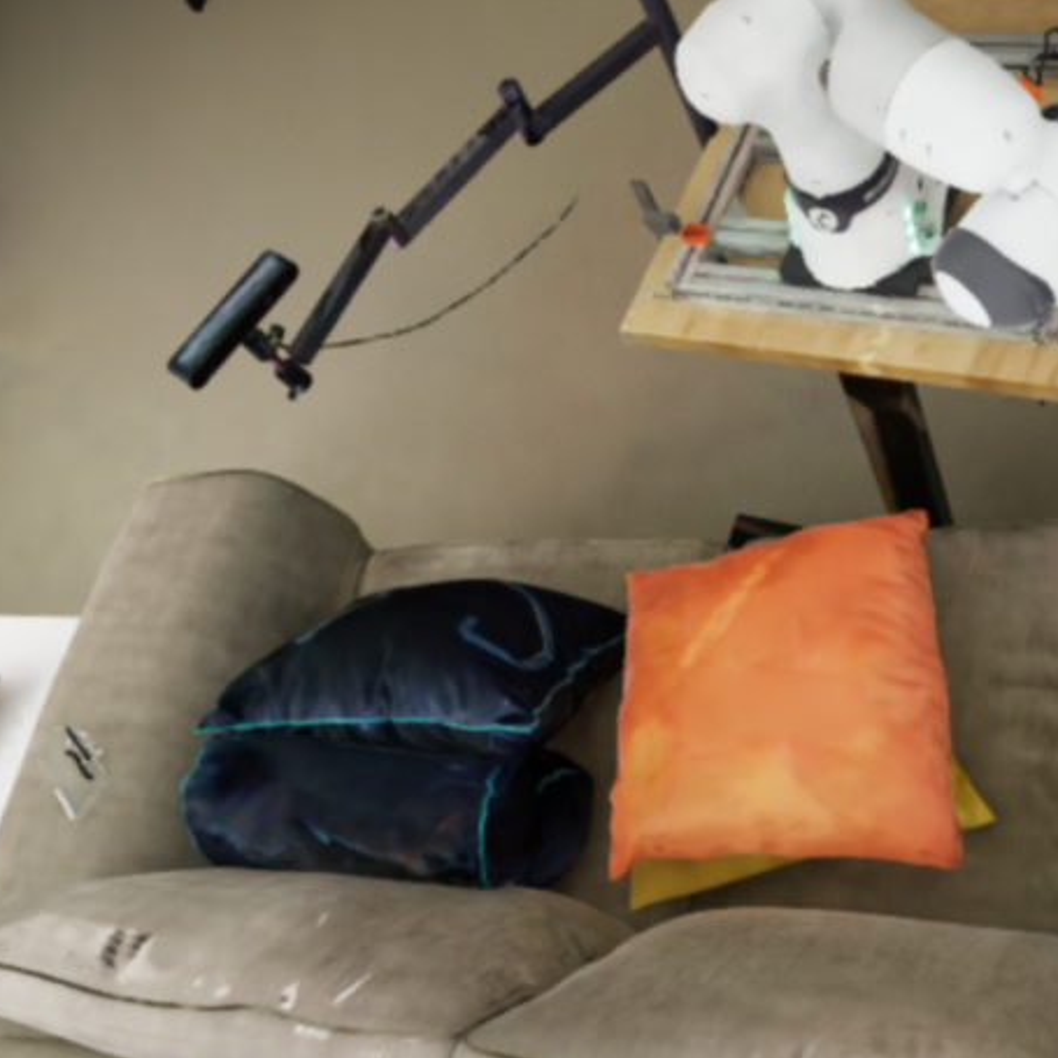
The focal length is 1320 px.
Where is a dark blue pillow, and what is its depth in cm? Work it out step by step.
Position in the image: (368, 682)
Endpoints: (274, 649), (609, 681)
Span in pixels = sqrt((609 - 274)^2 + (681 - 649)^2) = 337 px
Actual span: about 42.1 cm
Depth = focal length * actual span / span in pixels = 1320 * 42.1 / 337 = 164.9 cm
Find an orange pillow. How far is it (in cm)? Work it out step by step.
Position in the image: (796, 756)
Endpoints: (623, 698), (945, 687)
Span in pixels = sqrt((945 - 623)^2 + (698 - 687)^2) = 322 px
Actual span: about 36.4 cm
Depth = focal length * actual span / span in pixels = 1320 * 36.4 / 322 = 149.2 cm
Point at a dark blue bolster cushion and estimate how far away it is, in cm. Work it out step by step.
Position in the image: (470, 838)
Endpoints: (179, 798), (590, 824)
Span in pixels = sqrt((590 - 179)^2 + (824 - 798)^2) = 412 px
Actual span: about 48.7 cm
Depth = focal length * actual span / span in pixels = 1320 * 48.7 / 412 = 156.0 cm
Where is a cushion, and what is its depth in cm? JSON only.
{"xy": [435, 970], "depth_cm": 125.8}
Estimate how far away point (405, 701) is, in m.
1.488
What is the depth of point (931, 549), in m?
1.731
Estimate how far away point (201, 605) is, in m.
1.769
